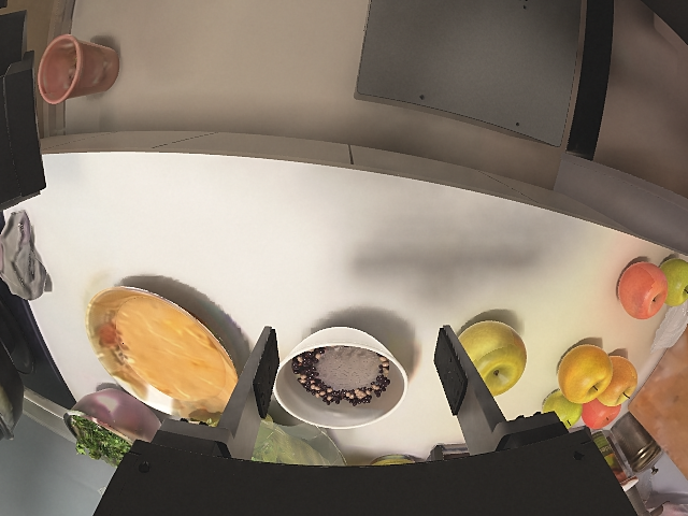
<question>Order the red apple at pixel (647, 292) and the point at (143, 457) by distance to the camera: which is closest?</question>
<answer>The point at (143, 457)</answer>
<question>Between the small pink container at pixel (52, 87) and the plate at pixel (124, 342), which is nearer the lens?</question>
<answer>The plate</answer>
<question>If you measured straight from the yellow apple at pixel (591, 366) to the gray cloth at pixel (14, 256) with a ruler, what would you get? [mm]</question>
<answer>732 millimetres</answer>
